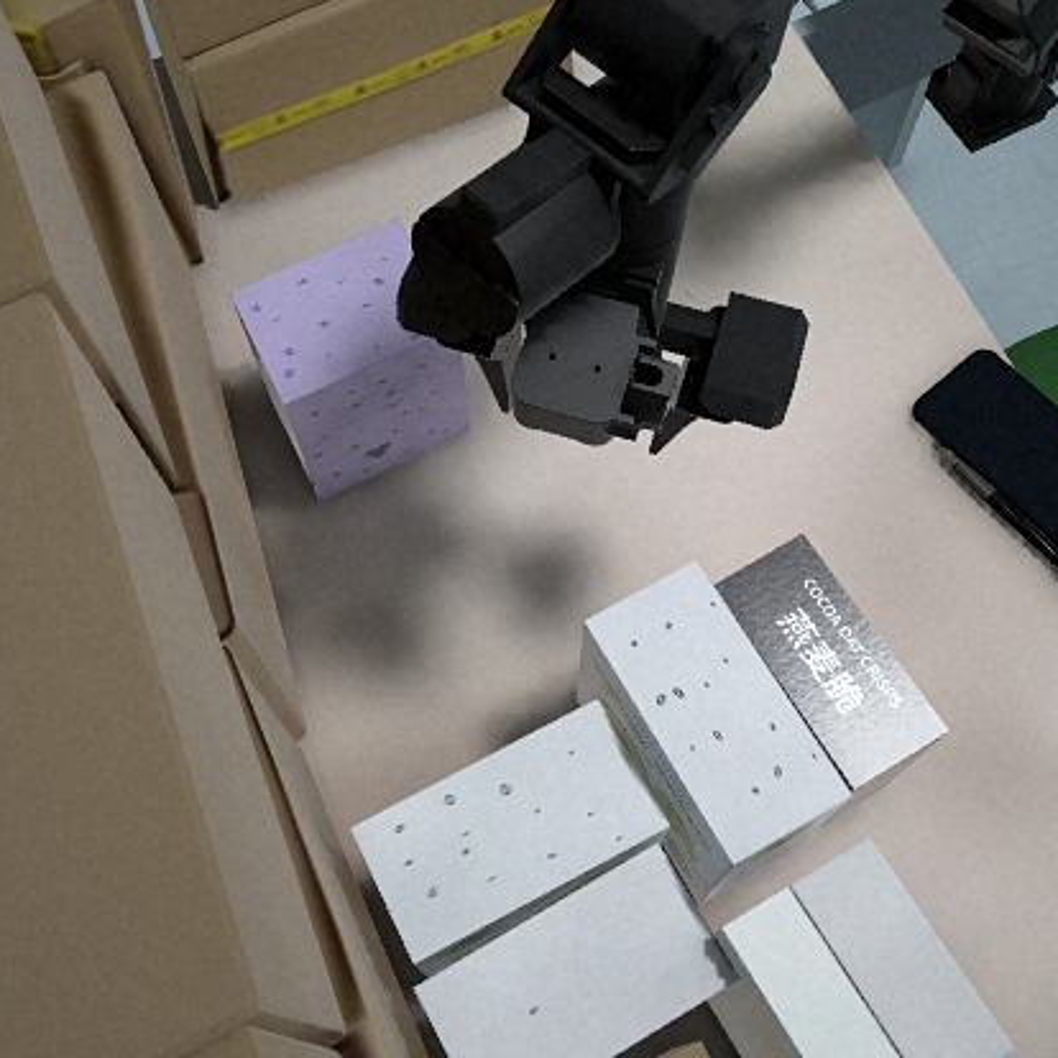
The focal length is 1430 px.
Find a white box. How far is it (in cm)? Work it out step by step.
Pixel: (701, 711)
Edge pixels: (624, 598), (780, 858)
Size in pixels = √((780 - 624)² + (858 - 598)²) = 303 px
Actual size ≈ 15.8 cm
Distance from the camera = focal length × actual size / size in pixels = 1430 × 15.8 / 303 = 74.6 cm
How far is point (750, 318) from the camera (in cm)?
65.4
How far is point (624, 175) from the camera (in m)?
0.535
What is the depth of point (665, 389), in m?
0.592
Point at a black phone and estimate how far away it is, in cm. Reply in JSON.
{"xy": [1015, 451], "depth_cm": 90.8}
